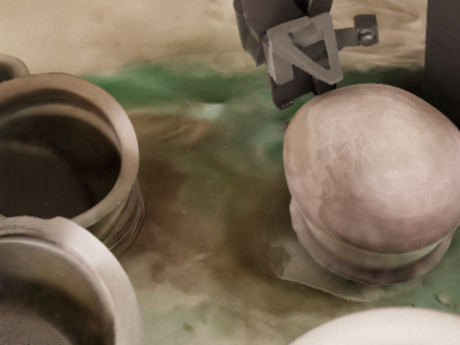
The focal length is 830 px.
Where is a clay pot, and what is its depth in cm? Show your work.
Pixel: (414, 190)
Edge pixels: (368, 83), (394, 283)
Apparent size = √((394 - 368)² + (283 - 83)²) = 202 px
Physical size ≈ 19.1 cm
Depth = focal length · physical size / apparent size = 830 · 19.1 / 202 = 78.5 cm
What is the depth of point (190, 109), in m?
1.016
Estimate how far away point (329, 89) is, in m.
0.914
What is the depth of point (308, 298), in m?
0.774
